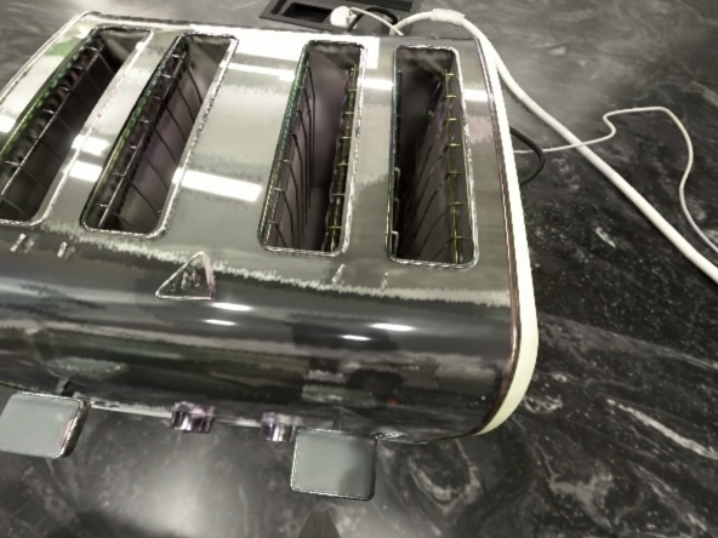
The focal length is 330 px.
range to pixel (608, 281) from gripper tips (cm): 35
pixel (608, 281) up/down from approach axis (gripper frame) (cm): down by 2
